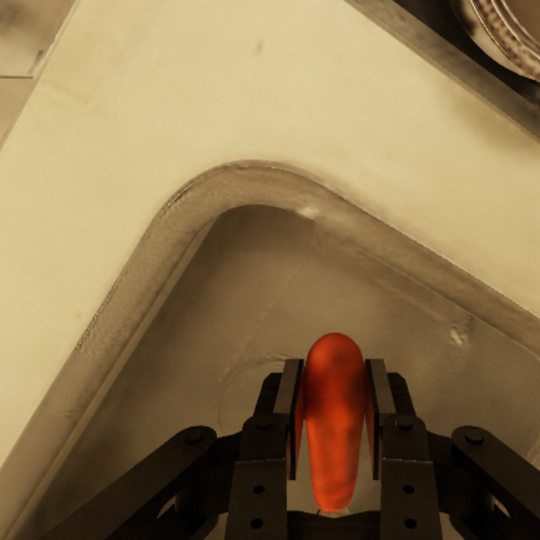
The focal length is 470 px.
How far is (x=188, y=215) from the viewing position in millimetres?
148

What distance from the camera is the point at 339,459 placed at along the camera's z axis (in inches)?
7.34

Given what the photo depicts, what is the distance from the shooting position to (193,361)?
0.813ft

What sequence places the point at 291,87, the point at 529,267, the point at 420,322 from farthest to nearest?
the point at 420,322
the point at 529,267
the point at 291,87

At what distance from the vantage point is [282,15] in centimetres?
13.0

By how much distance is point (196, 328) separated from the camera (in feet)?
0.791

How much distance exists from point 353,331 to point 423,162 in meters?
0.116

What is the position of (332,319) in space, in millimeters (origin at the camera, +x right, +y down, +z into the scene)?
(32, 24, 240)

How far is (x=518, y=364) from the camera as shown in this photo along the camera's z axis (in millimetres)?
203

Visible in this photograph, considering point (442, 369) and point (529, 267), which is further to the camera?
point (442, 369)

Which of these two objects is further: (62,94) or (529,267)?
(529,267)

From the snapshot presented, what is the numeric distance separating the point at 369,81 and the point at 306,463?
20.9 centimetres

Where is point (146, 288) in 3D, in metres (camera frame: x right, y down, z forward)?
(-0.037, 0.005, 0.157)

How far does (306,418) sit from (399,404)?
40mm

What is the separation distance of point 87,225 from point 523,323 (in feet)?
0.494

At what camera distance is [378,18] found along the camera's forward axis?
0.127 metres

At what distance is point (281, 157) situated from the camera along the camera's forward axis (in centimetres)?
14.6

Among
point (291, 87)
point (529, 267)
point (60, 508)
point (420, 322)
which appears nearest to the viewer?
point (291, 87)

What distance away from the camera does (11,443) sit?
7.24 inches

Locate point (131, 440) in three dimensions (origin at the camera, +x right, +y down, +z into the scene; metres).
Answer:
(-0.066, 0.082, 0.264)

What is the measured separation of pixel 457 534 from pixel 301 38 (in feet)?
0.674

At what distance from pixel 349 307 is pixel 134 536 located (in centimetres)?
14.3

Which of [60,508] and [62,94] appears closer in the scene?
[62,94]
